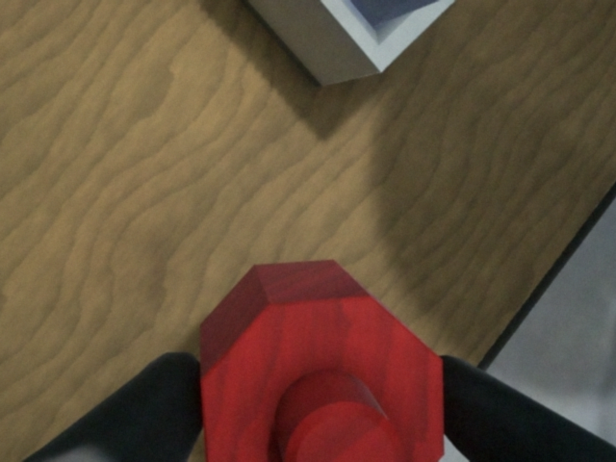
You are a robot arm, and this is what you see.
> If you measured from the camera, would the spot at x=154, y=60 or the spot at x=593, y=181 be closer?
the spot at x=154, y=60
> How far is the spot at x=340, y=268 to the spot at x=154, y=60?
approximately 96 mm
> From the camera, how far is the spot at x=7, y=321?
approximately 182 mm
> For this photo, is the spot at x=340, y=268 or the spot at x=202, y=266 closer to the camera?
the spot at x=340, y=268
> How long would a straight line from the spot at x=593, y=181 to the spot at x=202, y=266 be?
approximately 108 mm
> For this image, is the spot at x=298, y=116 less than 500 mm away from the camera? Answer yes or no.
yes
> Compute the depth of the spot at x=37, y=362 in camera coordinates.
approximately 185 mm
